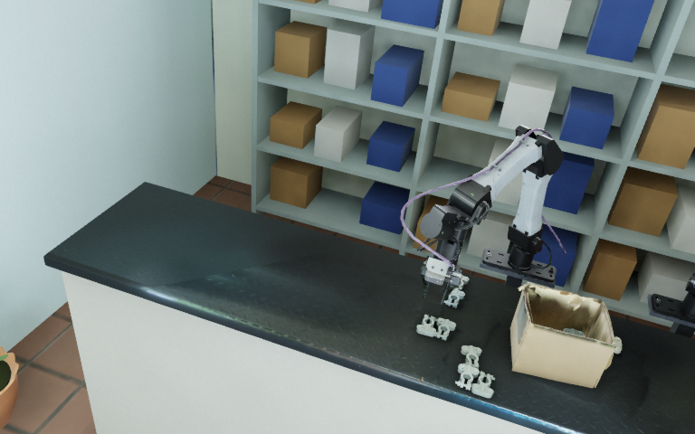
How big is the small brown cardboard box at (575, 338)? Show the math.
Real size ≈ 24.6 cm
Edges: (511, 324), (615, 348)
Size in the image = √((615 - 511)² + (348 - 324)²) = 107 px
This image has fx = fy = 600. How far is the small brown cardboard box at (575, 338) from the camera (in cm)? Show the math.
Depth = focal length · real size / size in the image = 600 · 24.6 / 107 = 137.9 cm
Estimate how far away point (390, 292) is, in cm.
157.4
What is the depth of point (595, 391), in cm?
135.2
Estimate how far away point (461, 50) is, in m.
3.00
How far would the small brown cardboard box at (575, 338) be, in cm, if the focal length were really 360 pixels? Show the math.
Depth = focal length · real size / size in the image = 360 · 24.6 / 107 = 82.8 cm
